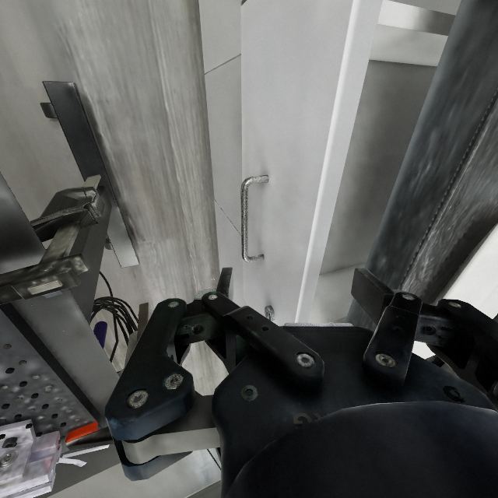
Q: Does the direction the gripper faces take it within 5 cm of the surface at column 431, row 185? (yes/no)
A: No
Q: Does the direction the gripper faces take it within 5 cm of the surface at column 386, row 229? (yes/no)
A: No
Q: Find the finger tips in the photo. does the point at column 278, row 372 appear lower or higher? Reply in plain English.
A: In the photo, the point at column 278, row 372 appears lower than the finger tips.
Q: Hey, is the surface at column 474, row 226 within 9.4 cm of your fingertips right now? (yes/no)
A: No
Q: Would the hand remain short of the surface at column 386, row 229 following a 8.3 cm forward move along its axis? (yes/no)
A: No
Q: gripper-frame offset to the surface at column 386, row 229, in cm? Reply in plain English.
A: Measured from the fingertips in the gripper's frame, the surface at column 386, row 229 lies 8.9 cm to the right, 2.5 cm up and 3.5 cm forward.
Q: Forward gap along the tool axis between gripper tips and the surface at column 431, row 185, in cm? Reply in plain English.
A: Looking down the gripper's axis, the fingertips are behind the surface at column 431, row 185 by 0.8 cm.
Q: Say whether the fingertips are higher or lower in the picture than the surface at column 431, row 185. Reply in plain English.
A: The fingertips are lower in the picture.
